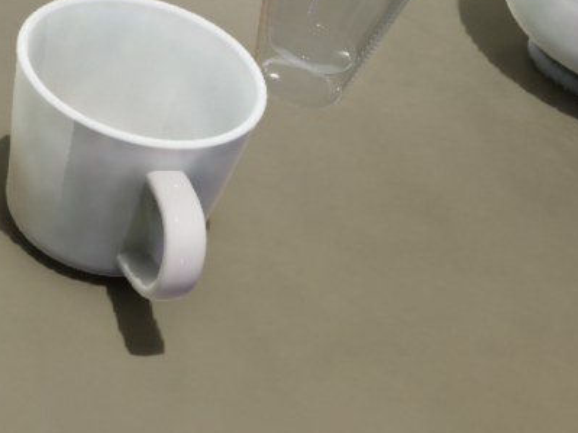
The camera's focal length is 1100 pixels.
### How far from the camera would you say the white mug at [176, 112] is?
0.437 metres

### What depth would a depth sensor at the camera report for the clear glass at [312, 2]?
0.483 metres

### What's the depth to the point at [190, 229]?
0.349 metres

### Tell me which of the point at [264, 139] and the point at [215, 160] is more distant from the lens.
the point at [264, 139]

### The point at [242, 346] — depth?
0.404 metres

